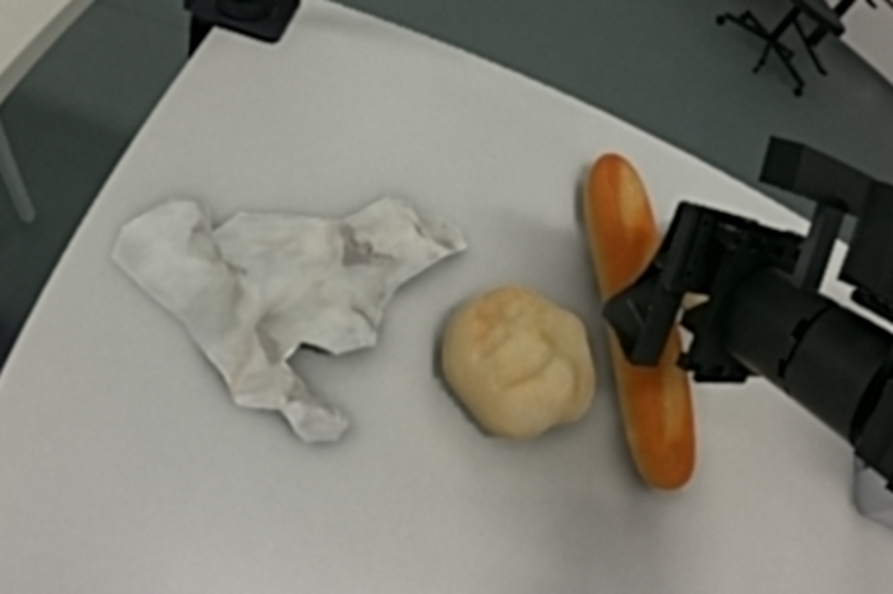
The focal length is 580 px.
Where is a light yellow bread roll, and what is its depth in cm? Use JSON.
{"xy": [512, 392], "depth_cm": 31.5}
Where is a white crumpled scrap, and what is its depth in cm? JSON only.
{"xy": [294, 292], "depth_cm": 33.6}
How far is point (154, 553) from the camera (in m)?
0.25
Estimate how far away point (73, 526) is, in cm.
24.4
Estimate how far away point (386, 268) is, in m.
0.36
